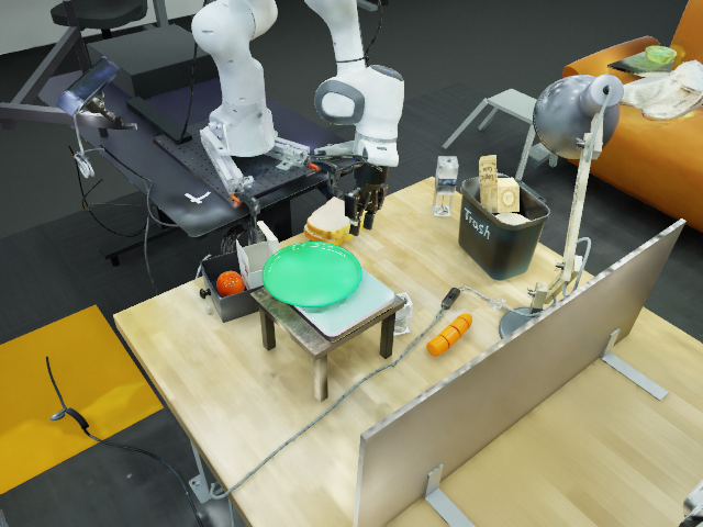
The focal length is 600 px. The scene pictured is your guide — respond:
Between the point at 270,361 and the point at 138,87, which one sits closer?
the point at 270,361

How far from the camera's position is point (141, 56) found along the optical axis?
207.1cm

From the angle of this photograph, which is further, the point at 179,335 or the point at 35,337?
the point at 35,337

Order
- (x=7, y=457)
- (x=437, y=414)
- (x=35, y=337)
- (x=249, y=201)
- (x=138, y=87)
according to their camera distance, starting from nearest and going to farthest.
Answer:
1. (x=437, y=414)
2. (x=249, y=201)
3. (x=7, y=457)
4. (x=138, y=87)
5. (x=35, y=337)

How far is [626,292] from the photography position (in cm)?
104.4

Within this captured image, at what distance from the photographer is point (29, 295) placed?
91.60 inches

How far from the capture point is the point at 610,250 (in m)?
2.598

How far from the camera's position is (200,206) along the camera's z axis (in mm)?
1545

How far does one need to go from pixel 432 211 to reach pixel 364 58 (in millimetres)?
434

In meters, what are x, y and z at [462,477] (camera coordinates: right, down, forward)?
(0.181, 0.347, 0.977)

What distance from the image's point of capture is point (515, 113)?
113.00 inches

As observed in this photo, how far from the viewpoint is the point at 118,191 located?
113.87 inches

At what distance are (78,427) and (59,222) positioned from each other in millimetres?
1168

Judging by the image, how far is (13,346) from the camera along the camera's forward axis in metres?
2.127

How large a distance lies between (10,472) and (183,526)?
1.837 ft

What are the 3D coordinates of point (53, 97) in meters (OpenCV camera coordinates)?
(-1.003, -0.559, 2.022)

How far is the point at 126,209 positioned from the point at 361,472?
2.350 meters
